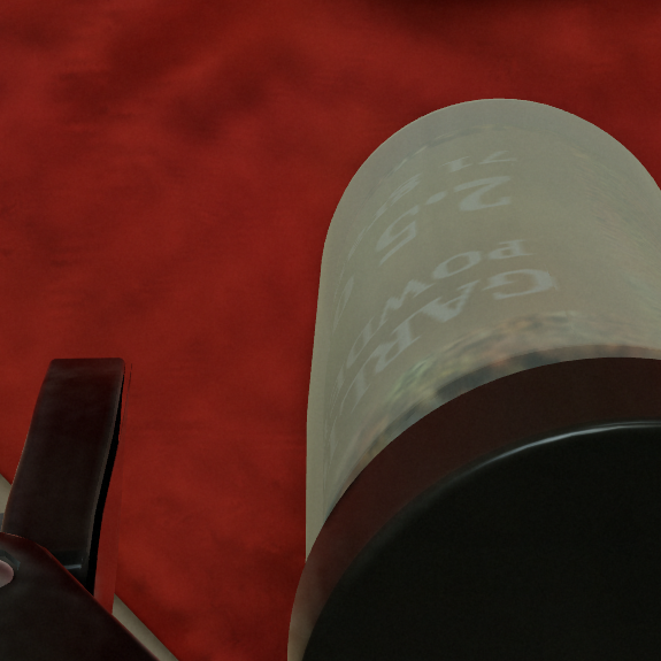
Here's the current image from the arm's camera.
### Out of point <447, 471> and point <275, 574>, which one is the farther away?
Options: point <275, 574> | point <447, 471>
point <275, 574>

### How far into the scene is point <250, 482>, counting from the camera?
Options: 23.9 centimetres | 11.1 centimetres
23.9 centimetres

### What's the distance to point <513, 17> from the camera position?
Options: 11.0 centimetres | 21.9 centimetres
21.9 centimetres

